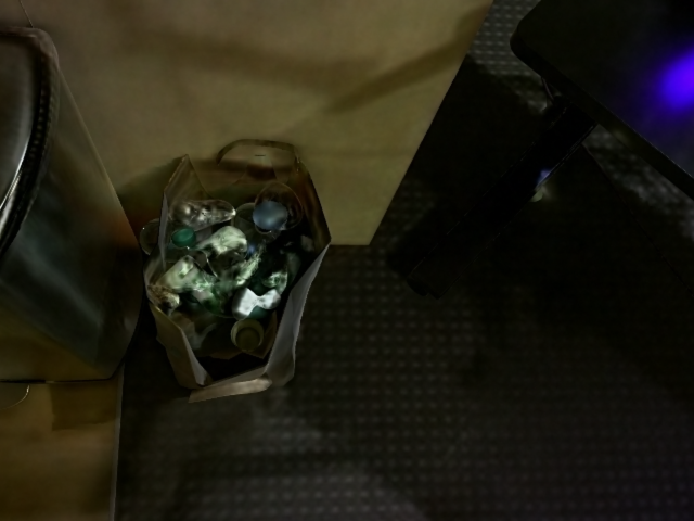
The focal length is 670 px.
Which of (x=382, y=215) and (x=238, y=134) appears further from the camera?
(x=382, y=215)

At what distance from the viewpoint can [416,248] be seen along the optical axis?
134.5 centimetres

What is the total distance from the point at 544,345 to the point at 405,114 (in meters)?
0.660

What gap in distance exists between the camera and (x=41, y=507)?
1.105 metres

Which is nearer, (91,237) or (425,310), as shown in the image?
(91,237)

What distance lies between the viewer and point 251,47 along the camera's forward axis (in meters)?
0.709

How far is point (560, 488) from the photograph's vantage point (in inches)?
48.54

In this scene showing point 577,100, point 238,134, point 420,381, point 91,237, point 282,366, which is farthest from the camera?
point 420,381

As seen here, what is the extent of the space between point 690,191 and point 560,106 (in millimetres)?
944

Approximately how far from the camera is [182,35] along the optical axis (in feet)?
2.246

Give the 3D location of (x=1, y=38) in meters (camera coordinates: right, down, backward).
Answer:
(-0.337, -0.216, -0.643)

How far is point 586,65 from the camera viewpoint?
623 mm

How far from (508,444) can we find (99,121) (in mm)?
900

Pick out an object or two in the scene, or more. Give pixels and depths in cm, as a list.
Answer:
- clear crumpled container (197,211): 98.7 cm

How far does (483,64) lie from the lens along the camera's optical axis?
4.947 ft

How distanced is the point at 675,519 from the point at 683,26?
96.0cm

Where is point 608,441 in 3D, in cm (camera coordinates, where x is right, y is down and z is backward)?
(49.5, 34.2, -127.4)

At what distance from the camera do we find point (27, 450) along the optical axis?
1.129 meters
